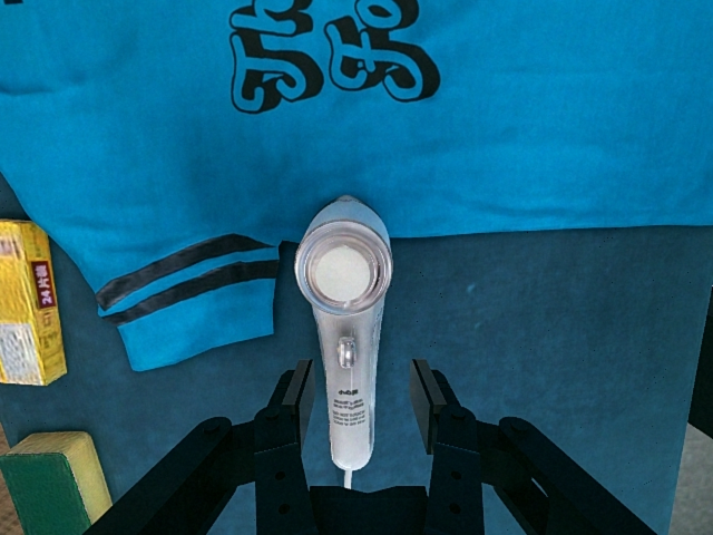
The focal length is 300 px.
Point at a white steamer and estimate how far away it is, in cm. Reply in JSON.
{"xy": [342, 360], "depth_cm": 18.8}
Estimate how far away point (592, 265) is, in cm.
27.3
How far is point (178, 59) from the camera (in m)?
0.23
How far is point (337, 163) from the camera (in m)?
0.25
